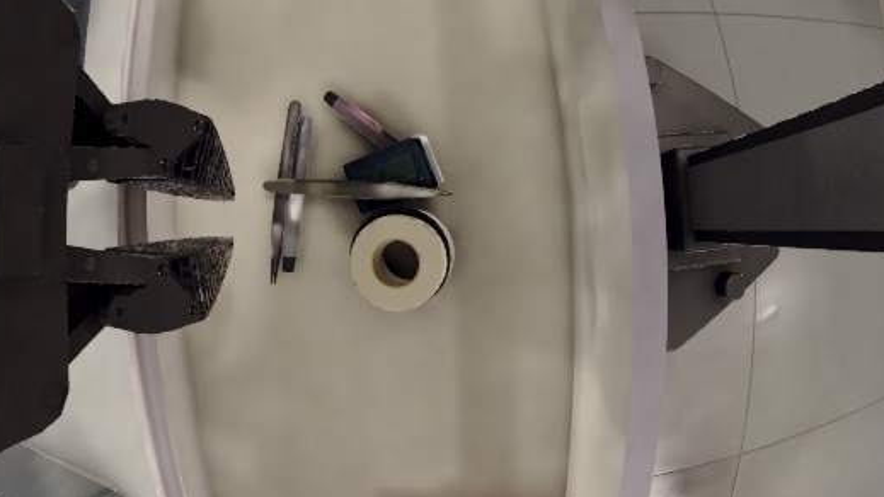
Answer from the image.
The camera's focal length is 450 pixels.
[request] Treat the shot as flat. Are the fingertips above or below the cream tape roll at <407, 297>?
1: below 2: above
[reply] 2
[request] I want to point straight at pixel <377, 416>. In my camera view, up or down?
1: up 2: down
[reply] 2
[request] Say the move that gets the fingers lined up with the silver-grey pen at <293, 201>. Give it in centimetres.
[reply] 0.9 centimetres to the right; 1.2 centimetres up
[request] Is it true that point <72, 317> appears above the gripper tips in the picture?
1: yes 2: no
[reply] 2
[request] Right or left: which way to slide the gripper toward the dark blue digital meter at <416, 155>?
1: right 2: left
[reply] 1
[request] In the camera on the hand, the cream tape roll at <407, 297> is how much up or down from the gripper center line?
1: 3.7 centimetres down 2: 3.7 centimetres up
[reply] 1
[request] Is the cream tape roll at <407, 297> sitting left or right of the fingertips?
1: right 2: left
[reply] 1
